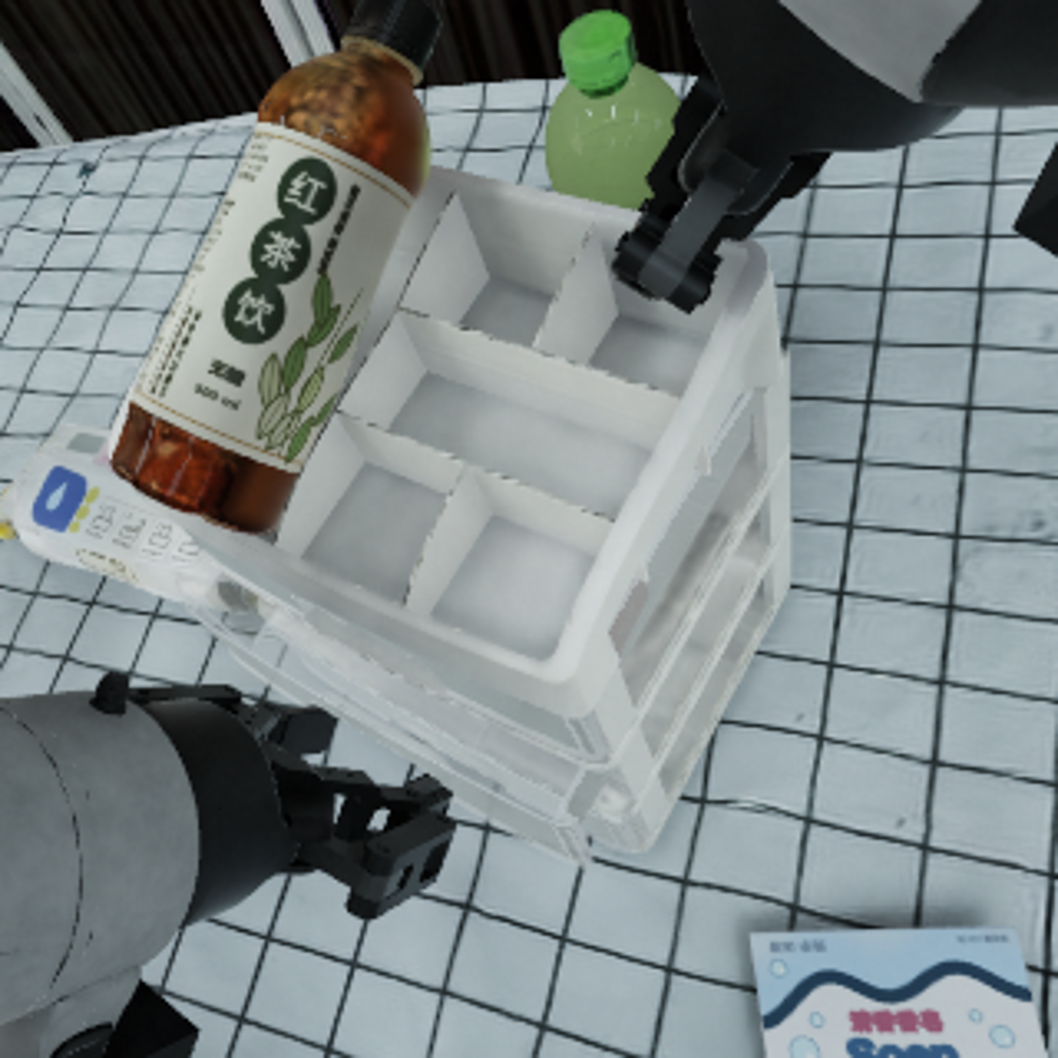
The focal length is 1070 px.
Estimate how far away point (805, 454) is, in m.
0.567
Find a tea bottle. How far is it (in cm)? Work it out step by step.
Location: (328, 157)
Edge pixels: (183, 512), (389, 46)
Apparent size = √((389 - 183)² + (512 - 46)²) = 510 px
Physical size ≈ 17.5 cm
Distance from the camera = focal length × physical size / apparent size = 1070 × 17.5 / 510 = 36.7 cm
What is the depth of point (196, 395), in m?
0.361
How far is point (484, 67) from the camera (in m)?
1.059
